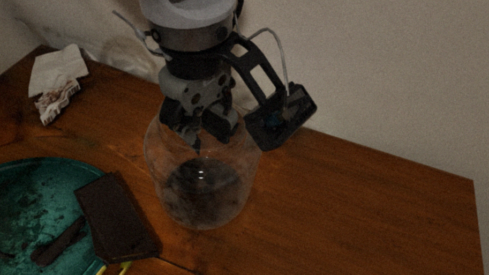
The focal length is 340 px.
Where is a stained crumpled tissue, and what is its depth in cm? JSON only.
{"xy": [56, 96], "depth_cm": 60.3}
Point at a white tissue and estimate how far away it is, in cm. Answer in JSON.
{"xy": [49, 66], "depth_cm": 66.7}
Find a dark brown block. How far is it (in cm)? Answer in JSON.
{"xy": [105, 194], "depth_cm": 46.8}
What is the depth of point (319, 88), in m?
0.581
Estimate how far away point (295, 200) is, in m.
0.511
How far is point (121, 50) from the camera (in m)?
0.707
